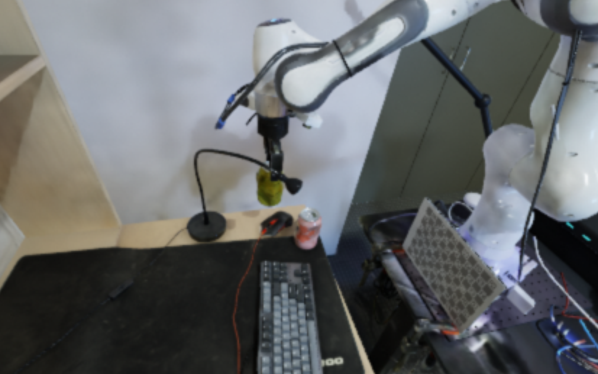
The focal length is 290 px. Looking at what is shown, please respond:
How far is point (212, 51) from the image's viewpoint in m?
0.945

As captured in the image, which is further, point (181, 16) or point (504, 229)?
point (181, 16)

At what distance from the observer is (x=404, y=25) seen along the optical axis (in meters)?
0.433

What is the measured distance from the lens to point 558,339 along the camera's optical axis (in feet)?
2.382

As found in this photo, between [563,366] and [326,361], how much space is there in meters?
0.560

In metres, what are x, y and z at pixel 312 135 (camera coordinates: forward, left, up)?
(1.241, -0.052, 0.215)

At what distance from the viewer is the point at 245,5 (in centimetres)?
89.4

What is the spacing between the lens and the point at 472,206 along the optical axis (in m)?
1.001

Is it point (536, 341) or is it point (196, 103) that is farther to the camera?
point (196, 103)

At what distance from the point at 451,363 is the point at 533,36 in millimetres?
1892

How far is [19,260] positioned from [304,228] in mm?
734

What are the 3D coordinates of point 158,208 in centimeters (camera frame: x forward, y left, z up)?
(126.0, 61.8, -9.3)

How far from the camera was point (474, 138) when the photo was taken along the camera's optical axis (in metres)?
2.092

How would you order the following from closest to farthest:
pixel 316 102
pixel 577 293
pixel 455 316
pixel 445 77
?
pixel 316 102 → pixel 455 316 → pixel 577 293 → pixel 445 77

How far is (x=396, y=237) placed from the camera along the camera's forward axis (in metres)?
0.961

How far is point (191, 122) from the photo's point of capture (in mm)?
1069

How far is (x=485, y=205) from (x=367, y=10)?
73.3 cm

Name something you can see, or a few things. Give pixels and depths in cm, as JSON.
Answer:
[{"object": "black desk mat", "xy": [148, 351], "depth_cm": 59.8}, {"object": "black desk lamp", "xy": [213, 226], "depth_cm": 86.6}, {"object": "yellow soda can", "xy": [265, 186], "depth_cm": 76.9}, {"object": "calibration board", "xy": [435, 258], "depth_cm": 76.4}, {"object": "black computer mouse", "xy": [267, 228], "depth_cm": 87.7}, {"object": "red soda can", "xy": [310, 229], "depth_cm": 79.1}]
